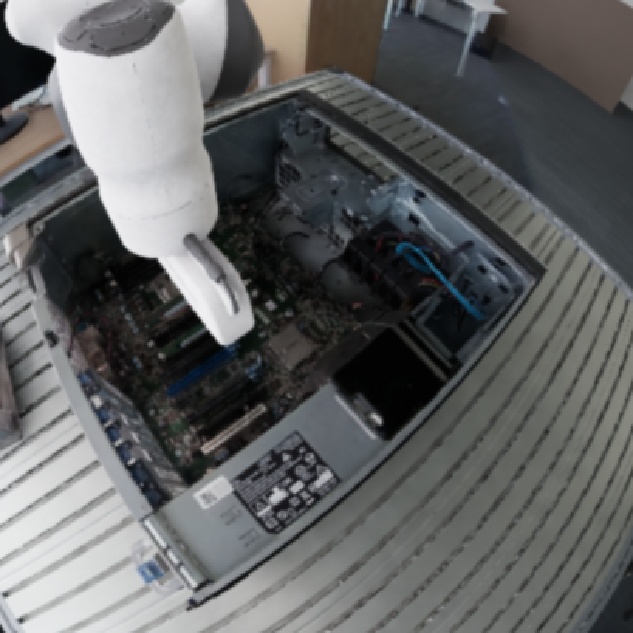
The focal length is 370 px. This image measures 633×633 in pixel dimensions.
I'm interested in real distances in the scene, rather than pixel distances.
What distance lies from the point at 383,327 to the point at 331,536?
25.1cm

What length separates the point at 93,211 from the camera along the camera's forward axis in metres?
0.38

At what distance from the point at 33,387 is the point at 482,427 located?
61.2cm

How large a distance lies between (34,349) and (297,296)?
40.3 centimetres

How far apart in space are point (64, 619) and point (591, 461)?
2.454 ft

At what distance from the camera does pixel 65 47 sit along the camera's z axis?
0.12 m

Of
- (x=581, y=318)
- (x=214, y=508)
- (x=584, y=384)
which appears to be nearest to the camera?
(x=214, y=508)

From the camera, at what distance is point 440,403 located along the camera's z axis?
0.28 metres

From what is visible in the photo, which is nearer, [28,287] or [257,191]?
[28,287]

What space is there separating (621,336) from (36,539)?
3.234 feet

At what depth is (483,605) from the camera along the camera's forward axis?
329mm

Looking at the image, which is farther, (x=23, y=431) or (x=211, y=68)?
(x=23, y=431)

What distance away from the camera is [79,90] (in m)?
0.14

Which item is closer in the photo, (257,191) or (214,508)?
(214,508)

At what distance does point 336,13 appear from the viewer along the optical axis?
0.94 metres

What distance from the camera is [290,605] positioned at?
32.4cm

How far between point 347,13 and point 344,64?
0.22 metres

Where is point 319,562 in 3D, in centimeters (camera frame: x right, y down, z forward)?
(0.6, 27.8, 35.2)

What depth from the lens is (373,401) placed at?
27.4cm

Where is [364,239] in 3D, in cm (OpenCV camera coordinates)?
(6.0, -9.5, 44.6)

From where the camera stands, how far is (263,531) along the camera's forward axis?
22.4 cm

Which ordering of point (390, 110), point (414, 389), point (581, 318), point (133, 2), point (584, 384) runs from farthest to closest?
point (390, 110) → point (581, 318) → point (584, 384) → point (414, 389) → point (133, 2)

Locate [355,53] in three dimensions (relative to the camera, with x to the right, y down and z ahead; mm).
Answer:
(158, -998, 1150)
